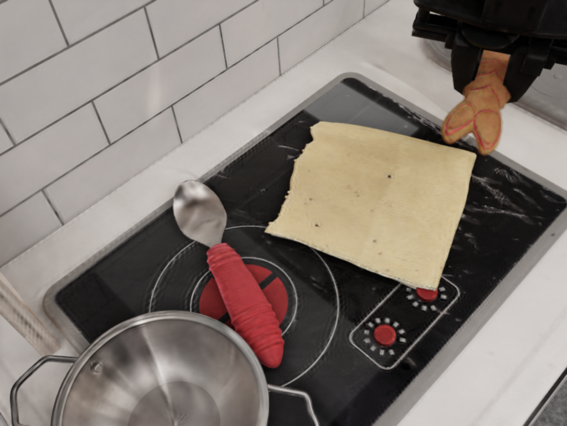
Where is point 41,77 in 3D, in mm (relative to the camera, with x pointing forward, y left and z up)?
(306, 127, 71)

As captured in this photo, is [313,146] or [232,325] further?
[313,146]

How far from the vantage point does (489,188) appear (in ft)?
1.218

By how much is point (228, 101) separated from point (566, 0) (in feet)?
0.747

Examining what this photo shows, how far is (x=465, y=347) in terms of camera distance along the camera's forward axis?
31.2 cm

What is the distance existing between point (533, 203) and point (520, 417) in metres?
0.136

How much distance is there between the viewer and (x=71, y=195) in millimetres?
367

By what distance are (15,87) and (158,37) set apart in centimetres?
8.9

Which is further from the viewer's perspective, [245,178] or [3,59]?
[245,178]

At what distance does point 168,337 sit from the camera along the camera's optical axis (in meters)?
0.303

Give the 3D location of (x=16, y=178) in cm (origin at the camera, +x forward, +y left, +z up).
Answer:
(33.1, 15.2, 1.9)

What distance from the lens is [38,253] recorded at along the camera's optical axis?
364mm

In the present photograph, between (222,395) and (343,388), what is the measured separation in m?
0.062

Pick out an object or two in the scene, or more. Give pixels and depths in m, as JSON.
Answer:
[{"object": "yellow rectangular sheet", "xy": [354, 218], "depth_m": 0.355}, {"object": "silver metal wok", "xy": [124, 364], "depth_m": 0.300}, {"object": "spoon", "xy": [254, 313], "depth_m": 0.310}]

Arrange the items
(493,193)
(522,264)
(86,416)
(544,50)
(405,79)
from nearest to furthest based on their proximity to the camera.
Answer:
(86,416) → (544,50) → (522,264) → (493,193) → (405,79)

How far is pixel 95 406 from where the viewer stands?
0.288m

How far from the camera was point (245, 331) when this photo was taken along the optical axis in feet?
1.005

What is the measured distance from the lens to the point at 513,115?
0.415 m
